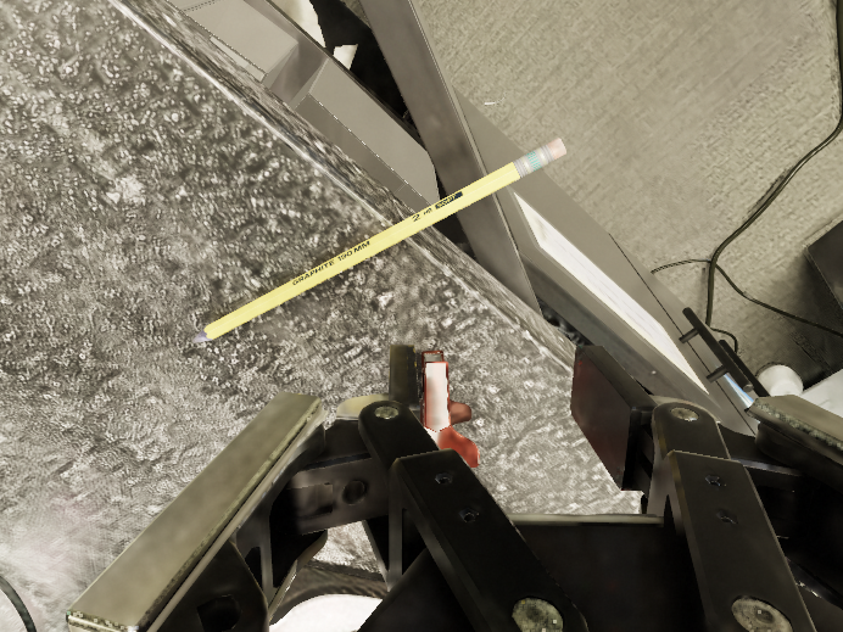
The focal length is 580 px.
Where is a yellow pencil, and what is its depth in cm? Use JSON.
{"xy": [451, 206], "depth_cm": 23.4}
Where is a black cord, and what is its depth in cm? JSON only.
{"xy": [712, 278], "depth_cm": 121.4}
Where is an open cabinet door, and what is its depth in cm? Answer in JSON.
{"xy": [447, 156], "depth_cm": 27.0}
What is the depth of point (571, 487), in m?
0.33
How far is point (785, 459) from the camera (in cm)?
10.9
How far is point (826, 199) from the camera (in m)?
1.14
